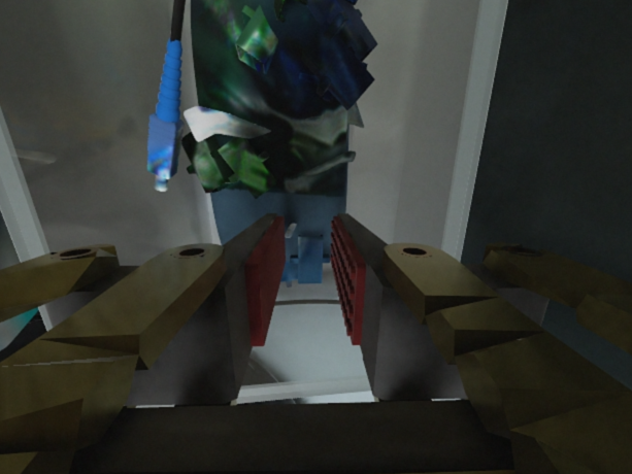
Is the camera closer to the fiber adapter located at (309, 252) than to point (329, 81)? No
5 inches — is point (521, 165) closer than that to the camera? Yes
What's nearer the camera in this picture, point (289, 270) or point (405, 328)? Point (405, 328)
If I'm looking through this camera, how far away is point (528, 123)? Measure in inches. About 2.4 inches
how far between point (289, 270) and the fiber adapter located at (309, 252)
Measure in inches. About 0.8 inches
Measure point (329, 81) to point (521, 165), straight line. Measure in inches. About 2.7 inches
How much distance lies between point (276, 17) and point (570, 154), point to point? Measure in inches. About 3.9 inches
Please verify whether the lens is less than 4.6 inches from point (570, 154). Yes
